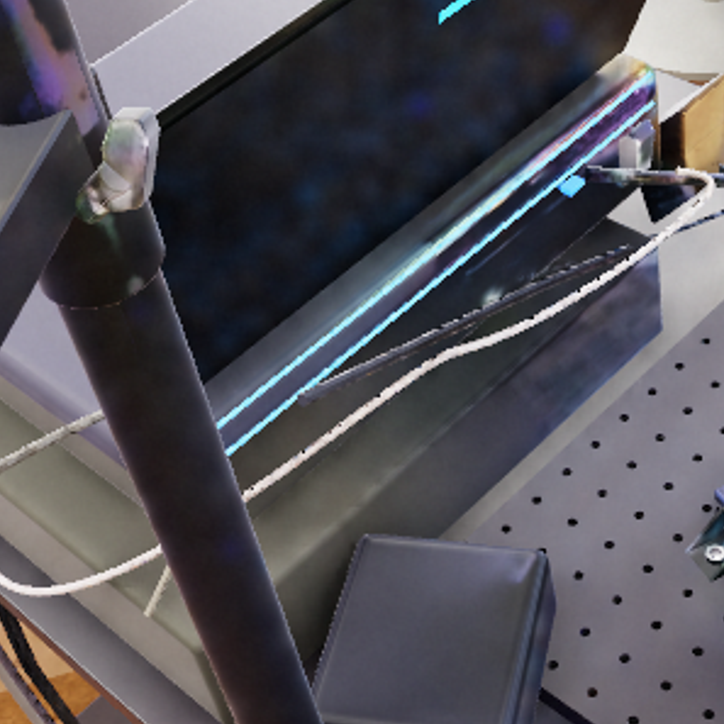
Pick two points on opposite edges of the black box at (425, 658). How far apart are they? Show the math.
Physical size ≈ 10.7 cm
Edges: (324, 644), (543, 676)
Apparent size = √((543 − 324)² + (676 − 644)²) = 221 px
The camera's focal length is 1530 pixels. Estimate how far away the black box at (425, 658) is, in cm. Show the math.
Distance = focal length × physical size / apparent size = 1530 × 10.7 / 221 = 74.1 cm
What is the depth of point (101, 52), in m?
1.27
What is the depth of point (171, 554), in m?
0.56
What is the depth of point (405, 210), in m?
0.77
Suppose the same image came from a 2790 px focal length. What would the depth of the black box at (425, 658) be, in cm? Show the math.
Distance = focal length × physical size / apparent size = 2790 × 10.7 / 221 = 135.1 cm
